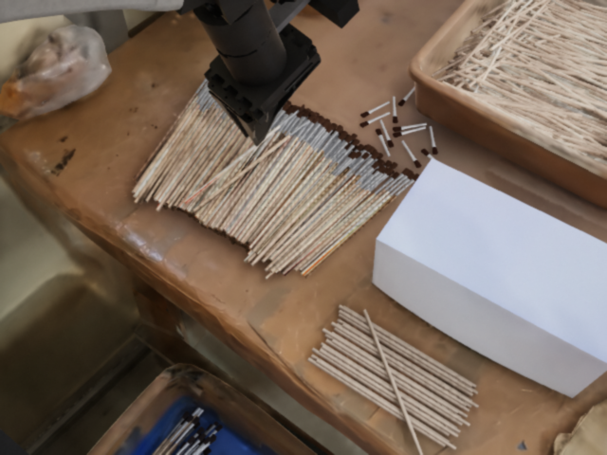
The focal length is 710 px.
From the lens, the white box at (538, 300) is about 24.4 in away.
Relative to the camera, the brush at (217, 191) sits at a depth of 29.6 in.
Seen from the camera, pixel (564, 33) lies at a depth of 35.1 in.
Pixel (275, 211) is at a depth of 29.5 in.
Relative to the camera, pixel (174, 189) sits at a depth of 30.0 in.
